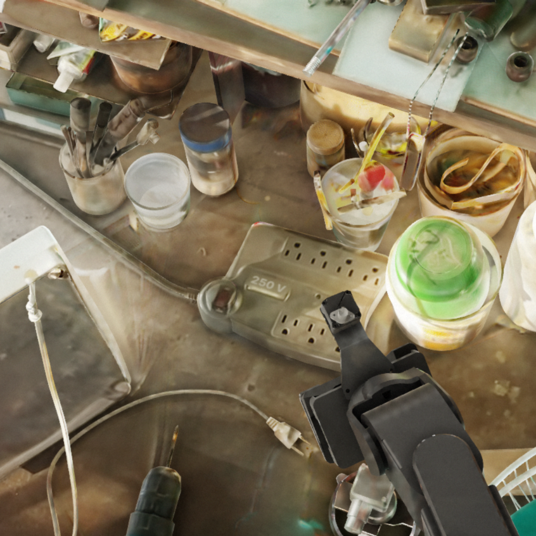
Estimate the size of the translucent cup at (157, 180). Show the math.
True span ≈ 7.7 cm
Endpoints: (157, 152), (157, 227)
Span in pixels = 227 − 152 = 75 px
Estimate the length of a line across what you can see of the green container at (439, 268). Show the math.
True span ≈ 9.9 cm
Endpoints: (387, 291), (483, 250)
Span in pixels = √((483 − 387)² + (291 − 250)²) = 104 px
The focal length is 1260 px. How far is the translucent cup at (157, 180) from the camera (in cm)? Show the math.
Distance = focal length × true span ÷ span in pixels = 1260 × 7.7 ÷ 75 = 129.4 cm
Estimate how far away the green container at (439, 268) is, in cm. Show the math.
Distance = focal length × true span ÷ span in pixels = 1260 × 9.9 ÷ 104 = 119.9 cm
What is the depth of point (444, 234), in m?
1.146
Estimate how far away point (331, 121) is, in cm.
128.5
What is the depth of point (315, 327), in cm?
122.3
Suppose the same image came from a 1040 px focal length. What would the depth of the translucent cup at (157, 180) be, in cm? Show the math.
Distance = focal length × true span ÷ span in pixels = 1040 × 7.7 ÷ 75 = 106.8 cm
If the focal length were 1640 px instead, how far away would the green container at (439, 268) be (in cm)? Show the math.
Distance = focal length × true span ÷ span in pixels = 1640 × 9.9 ÷ 104 = 156.1 cm
